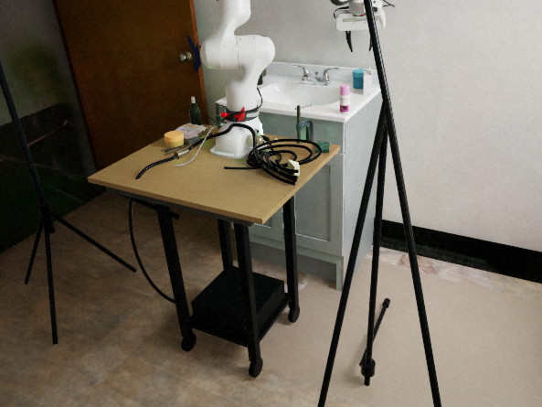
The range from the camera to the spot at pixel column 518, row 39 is 192 cm.
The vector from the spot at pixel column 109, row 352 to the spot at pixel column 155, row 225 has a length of 103 cm.
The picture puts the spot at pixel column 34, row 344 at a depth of 218 cm.
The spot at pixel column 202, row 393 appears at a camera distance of 189 cm.
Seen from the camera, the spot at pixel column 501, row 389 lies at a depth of 182 cm.
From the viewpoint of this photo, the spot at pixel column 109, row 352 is 211 cm away.
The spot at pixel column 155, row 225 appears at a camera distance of 300 cm.
